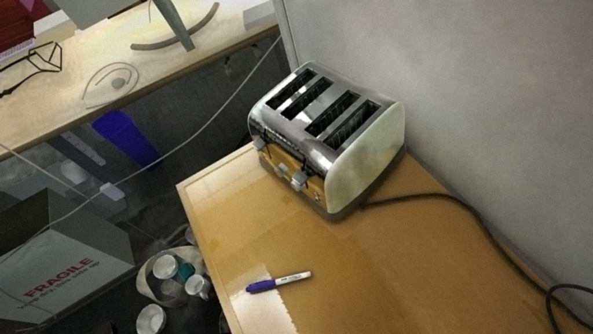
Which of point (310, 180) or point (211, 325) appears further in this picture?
point (211, 325)

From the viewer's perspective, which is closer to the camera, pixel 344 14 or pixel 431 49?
pixel 431 49

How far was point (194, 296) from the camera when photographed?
1483mm

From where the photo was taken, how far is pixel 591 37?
334 millimetres

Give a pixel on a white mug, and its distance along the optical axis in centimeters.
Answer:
[201,284], 150.1 centimeters

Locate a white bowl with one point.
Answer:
(153, 325)

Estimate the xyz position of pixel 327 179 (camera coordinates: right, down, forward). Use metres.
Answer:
(0.057, 0.023, 0.574)

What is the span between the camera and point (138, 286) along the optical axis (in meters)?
1.473

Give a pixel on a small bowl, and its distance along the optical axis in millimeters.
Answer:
(167, 268), 1578 millimeters

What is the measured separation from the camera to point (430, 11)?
0.510 m

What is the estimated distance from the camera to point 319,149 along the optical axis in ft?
1.926

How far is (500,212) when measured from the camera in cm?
62.6

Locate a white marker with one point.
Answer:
(298, 277)

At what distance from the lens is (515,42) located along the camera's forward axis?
41.1 centimetres

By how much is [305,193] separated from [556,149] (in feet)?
1.455

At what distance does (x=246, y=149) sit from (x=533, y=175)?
0.628 m

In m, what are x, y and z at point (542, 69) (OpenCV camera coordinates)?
(0.315, -0.124, 0.399)

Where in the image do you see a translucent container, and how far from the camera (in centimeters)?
(169,286), 147.2 centimeters

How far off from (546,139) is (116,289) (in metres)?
1.832

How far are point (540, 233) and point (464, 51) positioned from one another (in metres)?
0.353

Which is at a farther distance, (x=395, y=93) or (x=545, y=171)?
(x=395, y=93)

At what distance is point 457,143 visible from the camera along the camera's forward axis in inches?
24.79
